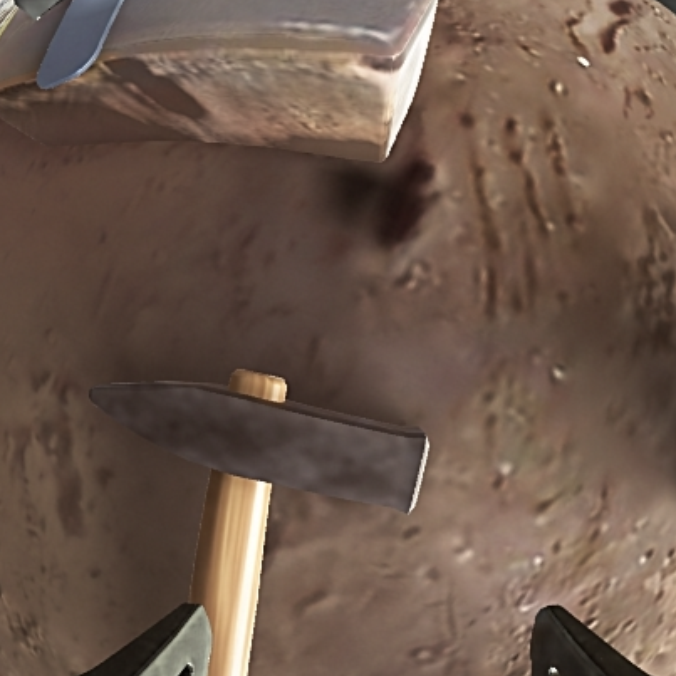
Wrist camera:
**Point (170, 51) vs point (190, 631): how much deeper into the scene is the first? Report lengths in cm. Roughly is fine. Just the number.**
6

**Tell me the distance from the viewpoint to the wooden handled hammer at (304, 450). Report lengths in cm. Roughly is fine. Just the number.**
16

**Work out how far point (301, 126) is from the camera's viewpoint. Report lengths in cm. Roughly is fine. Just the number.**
18

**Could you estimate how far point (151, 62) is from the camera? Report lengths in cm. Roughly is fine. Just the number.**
14

